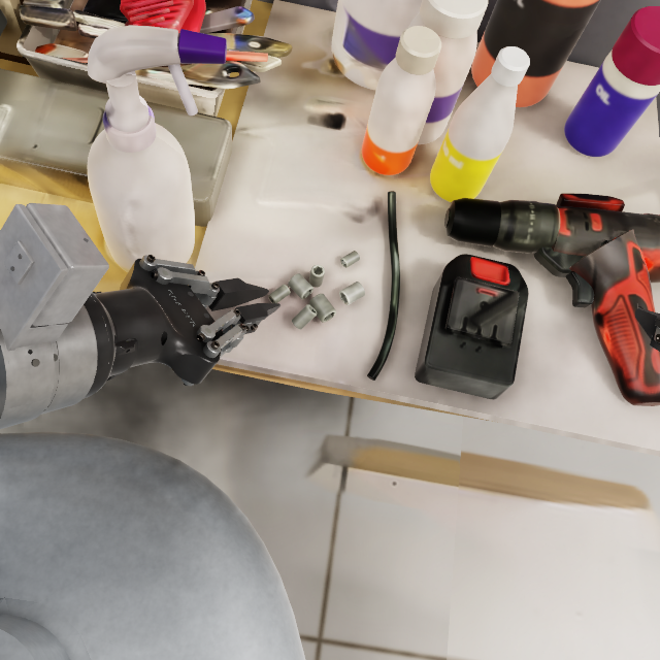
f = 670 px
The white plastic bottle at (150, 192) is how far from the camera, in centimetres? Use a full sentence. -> Looking through the camera, the white plastic bottle at (150, 192) is about 45.9 cm away.
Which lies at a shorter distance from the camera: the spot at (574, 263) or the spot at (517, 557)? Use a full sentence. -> Between the spot at (574, 263) and the spot at (517, 557), the lens is nearest to the spot at (574, 263).
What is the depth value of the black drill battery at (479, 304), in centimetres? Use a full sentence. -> The camera is separated from the black drill battery at (479, 304) by 53.4 cm.
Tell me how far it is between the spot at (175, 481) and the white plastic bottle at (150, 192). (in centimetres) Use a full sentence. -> The distance separating the spot at (175, 481) and the white plastic bottle at (150, 192) is roughly 23.5 cm.
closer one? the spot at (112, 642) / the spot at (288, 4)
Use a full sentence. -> Between the spot at (112, 642) and the spot at (288, 4), the one that comes first in depth is the spot at (112, 642).
